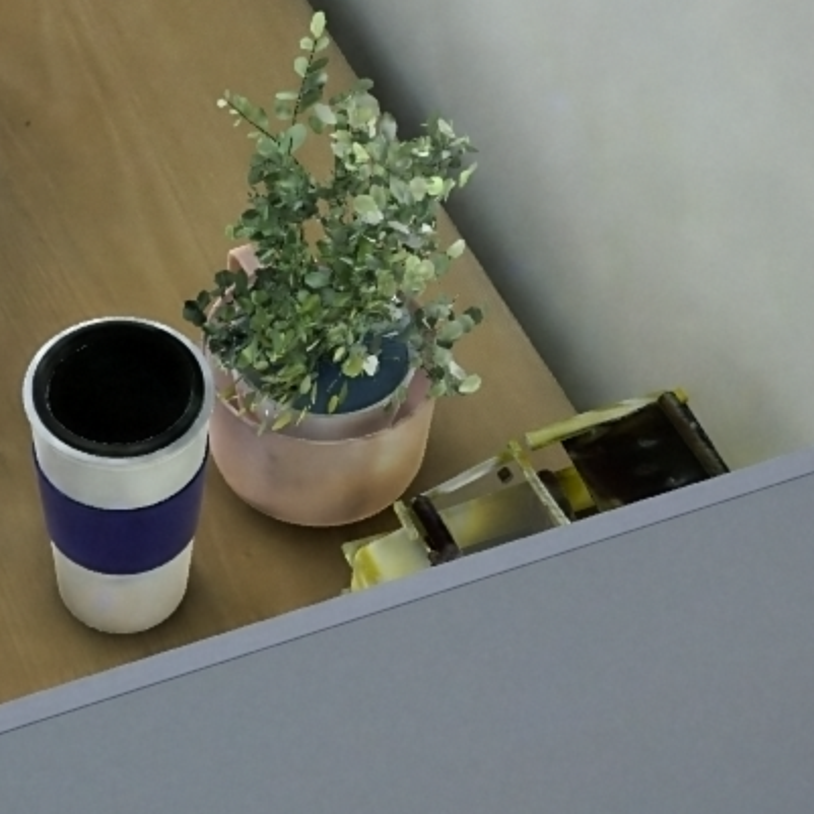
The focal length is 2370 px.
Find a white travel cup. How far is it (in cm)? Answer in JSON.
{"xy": [120, 538], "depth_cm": 113.1}
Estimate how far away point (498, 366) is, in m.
1.331
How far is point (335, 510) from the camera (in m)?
1.227
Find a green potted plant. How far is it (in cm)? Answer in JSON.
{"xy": [301, 358], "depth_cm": 113.3}
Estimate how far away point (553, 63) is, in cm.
129.5
